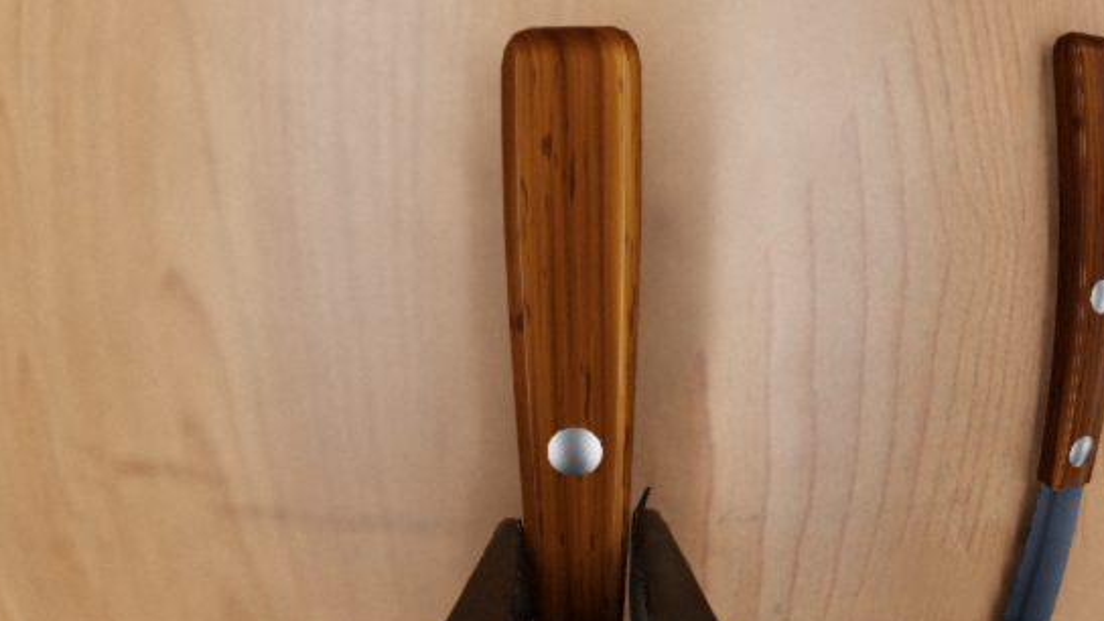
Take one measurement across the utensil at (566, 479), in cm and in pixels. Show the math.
True span: about 1.5 cm
Opposite edges: (520, 479), (630, 479)
Apparent span = 630 - 520 = 110 px
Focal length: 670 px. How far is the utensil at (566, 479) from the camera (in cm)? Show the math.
Distance = focal length * true span / apparent span = 670 * 1.5 / 110 = 9.1 cm
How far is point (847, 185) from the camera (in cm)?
11.9
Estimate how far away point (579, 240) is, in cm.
8.2
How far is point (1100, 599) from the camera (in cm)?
12.6
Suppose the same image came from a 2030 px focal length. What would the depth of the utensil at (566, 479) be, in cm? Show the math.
Distance = focal length * true span / apparent span = 2030 * 1.5 / 110 = 27.7 cm
